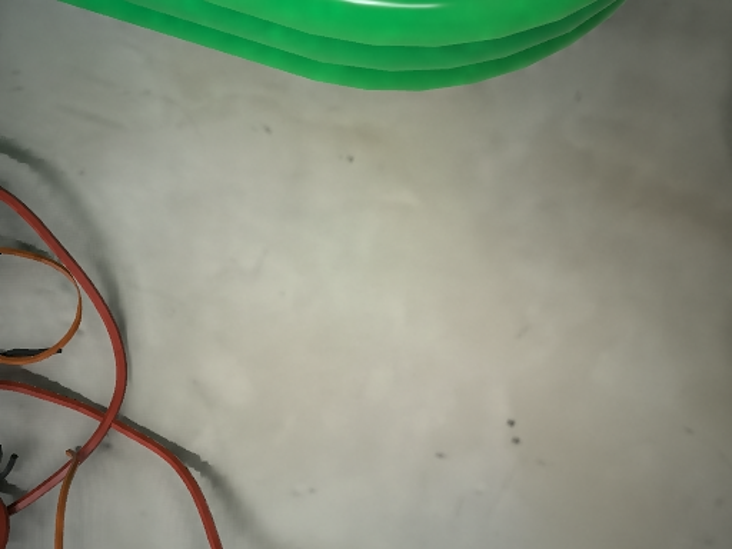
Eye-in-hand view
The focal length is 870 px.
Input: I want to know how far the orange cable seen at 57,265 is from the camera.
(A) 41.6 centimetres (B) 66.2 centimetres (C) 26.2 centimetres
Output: C
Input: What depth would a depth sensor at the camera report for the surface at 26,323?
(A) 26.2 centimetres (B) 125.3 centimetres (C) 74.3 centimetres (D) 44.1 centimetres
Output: A
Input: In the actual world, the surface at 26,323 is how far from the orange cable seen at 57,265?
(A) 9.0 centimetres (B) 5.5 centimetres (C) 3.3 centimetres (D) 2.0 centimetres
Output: D
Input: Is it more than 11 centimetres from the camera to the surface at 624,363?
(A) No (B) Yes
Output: B
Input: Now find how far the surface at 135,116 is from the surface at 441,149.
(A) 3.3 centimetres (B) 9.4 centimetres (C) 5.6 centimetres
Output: B
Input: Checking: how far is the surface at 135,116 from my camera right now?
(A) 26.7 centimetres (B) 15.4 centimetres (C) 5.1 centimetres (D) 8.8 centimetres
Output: A
